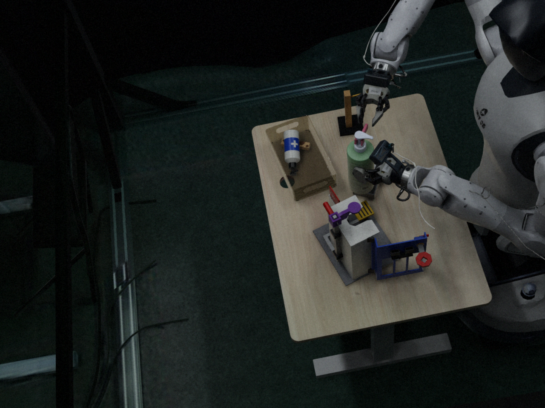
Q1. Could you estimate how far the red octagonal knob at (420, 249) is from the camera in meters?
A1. Approximately 2.23 m.

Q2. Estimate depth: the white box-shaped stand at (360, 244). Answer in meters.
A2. Approximately 2.24 m.

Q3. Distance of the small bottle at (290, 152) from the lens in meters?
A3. Approximately 2.61 m.

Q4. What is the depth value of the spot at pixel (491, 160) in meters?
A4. Approximately 2.27 m.

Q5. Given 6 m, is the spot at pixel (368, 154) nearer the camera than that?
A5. Yes.

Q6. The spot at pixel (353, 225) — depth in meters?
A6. Approximately 2.50 m.

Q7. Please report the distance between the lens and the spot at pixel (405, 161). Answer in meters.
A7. Approximately 2.30 m.

